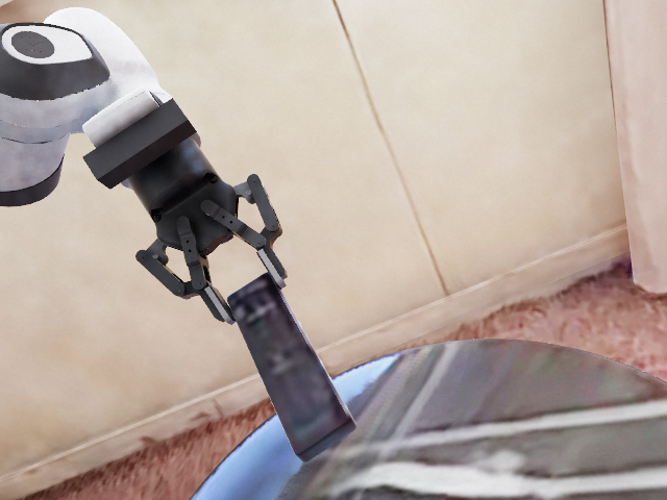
The distance between the lens and the black remote control near column 289, row 373 is 0.467 m.
Taking the spot at pixel column 448, row 491 as the reference, the spot at pixel column 164, row 238 is farther away by 0.105 m.
Looking at the spot at pixel column 611, row 343 and the spot at pixel column 238, row 450, what sits nearer the lens is the spot at pixel column 238, row 450.
The camera is separated from the spot at pixel column 519, row 298 by 1.285 m.
From the lens, the spot at pixel column 347, row 497 is about 0.469 m away.
The camera depth at the spot at pixel column 665, row 378 is 0.998 m.
The Euclidean distance from the black remote control near column 289, row 373 to the spot at pixel column 611, row 343 measures 0.851 m.
